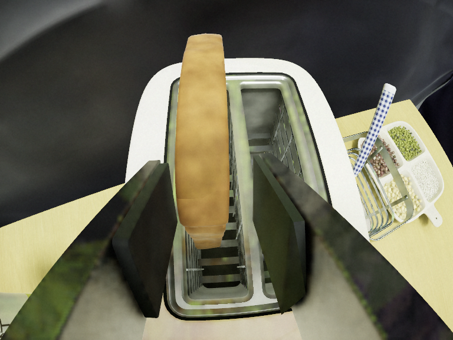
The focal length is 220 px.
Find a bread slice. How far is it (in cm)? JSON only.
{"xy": [196, 200], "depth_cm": 6.4}
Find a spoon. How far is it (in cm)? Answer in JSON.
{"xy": [387, 95], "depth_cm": 16.9}
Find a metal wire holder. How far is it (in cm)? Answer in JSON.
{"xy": [409, 216], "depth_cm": 16.5}
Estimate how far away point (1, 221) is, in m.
0.41
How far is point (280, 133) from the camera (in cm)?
17.3
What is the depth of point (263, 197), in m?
0.06
